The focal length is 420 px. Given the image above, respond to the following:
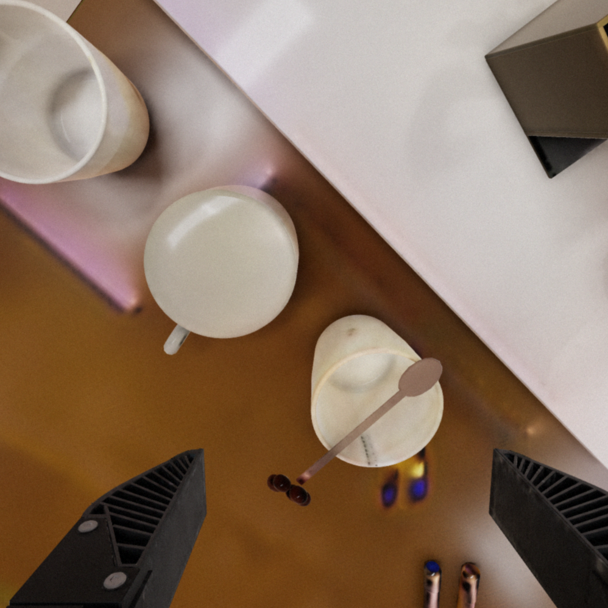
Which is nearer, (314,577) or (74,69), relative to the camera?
(74,69)

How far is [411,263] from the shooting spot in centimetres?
29.4

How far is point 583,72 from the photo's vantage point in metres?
0.195

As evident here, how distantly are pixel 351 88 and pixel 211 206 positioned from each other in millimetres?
122

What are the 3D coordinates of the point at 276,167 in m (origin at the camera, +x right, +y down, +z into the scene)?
(-0.020, -0.098, 0.301)

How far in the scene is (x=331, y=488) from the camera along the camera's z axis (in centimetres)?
38.2

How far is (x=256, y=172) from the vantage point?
30.2 centimetres

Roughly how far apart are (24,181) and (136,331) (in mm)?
147

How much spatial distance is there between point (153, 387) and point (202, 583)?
0.696ft

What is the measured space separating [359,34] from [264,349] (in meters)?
0.228

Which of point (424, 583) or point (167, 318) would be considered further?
point (424, 583)

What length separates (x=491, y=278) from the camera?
29.8cm

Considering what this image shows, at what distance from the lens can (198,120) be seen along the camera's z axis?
290mm

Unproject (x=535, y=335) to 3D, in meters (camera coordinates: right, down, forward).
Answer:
(0.172, 0.024, 0.312)

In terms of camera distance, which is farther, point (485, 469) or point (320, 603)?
point (320, 603)

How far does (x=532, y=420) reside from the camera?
1.206ft

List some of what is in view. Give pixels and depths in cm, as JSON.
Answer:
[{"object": "brown utensil", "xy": [410, 383], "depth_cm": 24.7}, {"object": "blue-tipped marker", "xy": [433, 577], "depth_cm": 39.3}]

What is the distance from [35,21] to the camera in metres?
0.206
